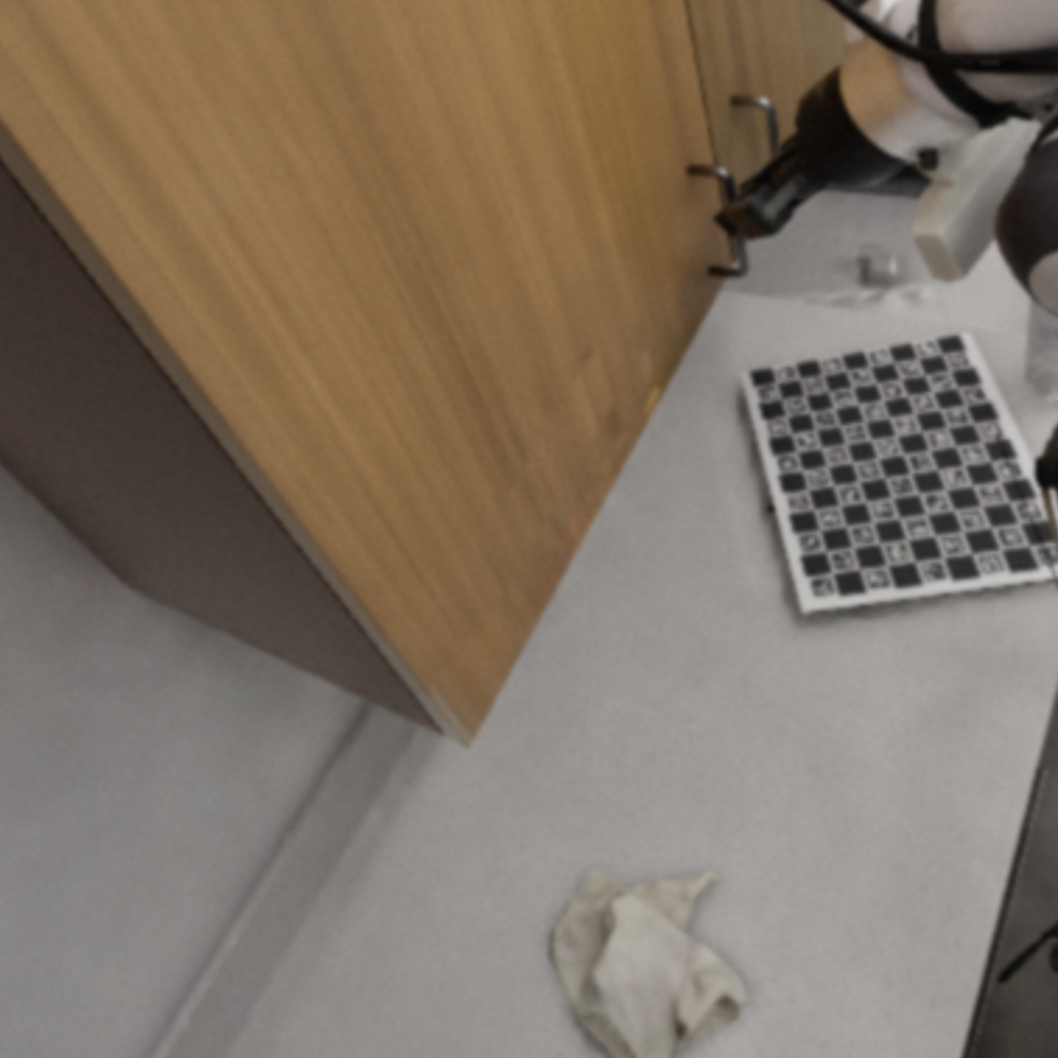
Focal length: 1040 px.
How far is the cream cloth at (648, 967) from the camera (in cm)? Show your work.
Actual size ~ 15.1 cm
Opposite edges: (562, 988), (713, 952)
Apparent size = sqrt((713 - 562)**2 + (988 - 952)**2) = 155 px
Depth = focal length * actual size / apparent size = 1040 * 15.1 / 155 = 101.3 cm
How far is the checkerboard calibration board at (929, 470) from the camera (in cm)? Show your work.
Actual size ~ 29.8 cm
Opposite edges: (773, 499), (1029, 453)
Apparent size = sqrt((1029 - 773)**2 + (499 - 453)**2) = 260 px
Depth = focal length * actual size / apparent size = 1040 * 29.8 / 260 = 119.2 cm
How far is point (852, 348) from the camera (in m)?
1.420
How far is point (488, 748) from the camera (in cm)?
120.2
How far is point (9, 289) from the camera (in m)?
0.450
